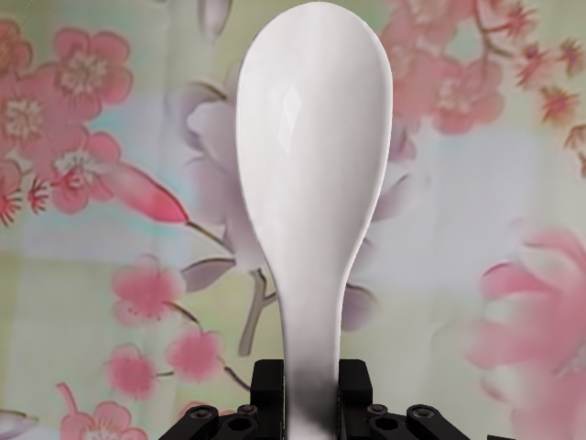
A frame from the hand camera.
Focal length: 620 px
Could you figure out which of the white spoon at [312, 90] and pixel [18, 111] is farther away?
pixel [18, 111]
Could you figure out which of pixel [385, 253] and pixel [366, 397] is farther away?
pixel [385, 253]
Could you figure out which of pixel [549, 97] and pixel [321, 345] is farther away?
pixel [549, 97]
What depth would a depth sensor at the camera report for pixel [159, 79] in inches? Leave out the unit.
8.8
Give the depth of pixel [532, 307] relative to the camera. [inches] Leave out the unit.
8.6
